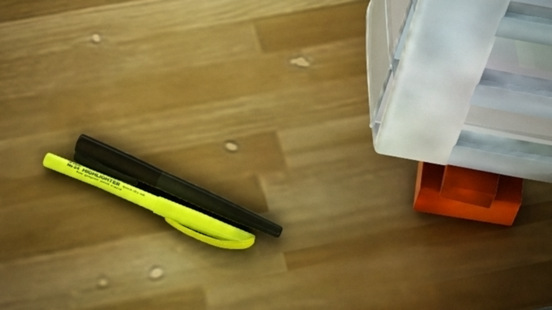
From the viewpoint of this photo, the orange-red block located at (453, 194) is 1.30 meters away.
The scene depth at the black pen located at (135, 167) is 1.33 meters.
The distance between the lens and point (56, 6) is 1.39 meters.
From the viewpoint of this photo, point (226, 141) is 1.35 meters away.
Relative to the camera, point (278, 210) sits at a depth of 1.34 meters.
